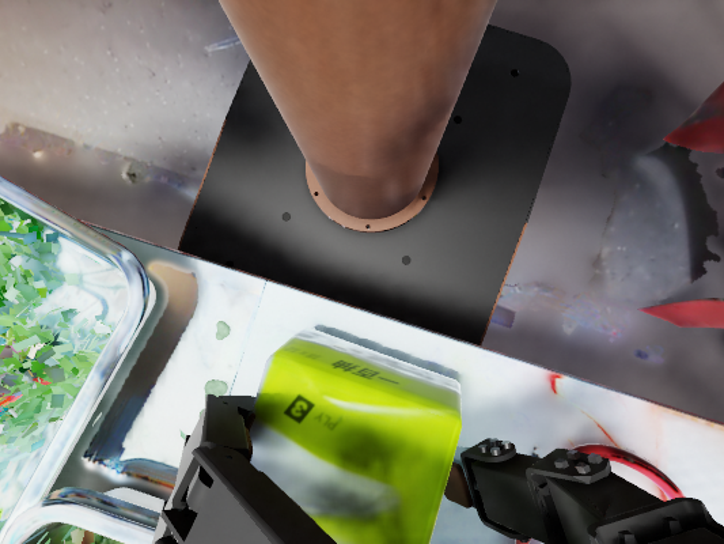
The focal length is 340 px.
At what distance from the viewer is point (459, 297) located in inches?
19.05

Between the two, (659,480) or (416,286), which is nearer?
(659,480)

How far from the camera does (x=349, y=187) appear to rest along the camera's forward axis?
1.124 feet

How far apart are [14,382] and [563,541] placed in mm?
285

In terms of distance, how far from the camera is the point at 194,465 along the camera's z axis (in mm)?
108

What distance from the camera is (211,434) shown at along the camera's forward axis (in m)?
0.12

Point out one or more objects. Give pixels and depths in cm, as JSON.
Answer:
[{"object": "red handled scissors", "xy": [643, 467], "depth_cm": 20.1}]

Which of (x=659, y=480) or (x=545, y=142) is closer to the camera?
(x=659, y=480)

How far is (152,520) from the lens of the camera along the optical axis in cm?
18.7

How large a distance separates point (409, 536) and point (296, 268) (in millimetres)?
388

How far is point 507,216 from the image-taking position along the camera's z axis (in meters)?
0.49

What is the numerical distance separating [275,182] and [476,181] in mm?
294

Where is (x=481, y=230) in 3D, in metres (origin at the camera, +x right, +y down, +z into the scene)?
(0.171, -0.059, 0.488)

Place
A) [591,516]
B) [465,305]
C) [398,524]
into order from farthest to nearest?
[465,305] > [398,524] > [591,516]

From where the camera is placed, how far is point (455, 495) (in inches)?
6.34

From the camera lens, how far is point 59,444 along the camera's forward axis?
181mm

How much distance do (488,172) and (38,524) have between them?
1.792 feet

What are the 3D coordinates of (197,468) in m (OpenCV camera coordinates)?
(-0.052, 0.062, 0.108)
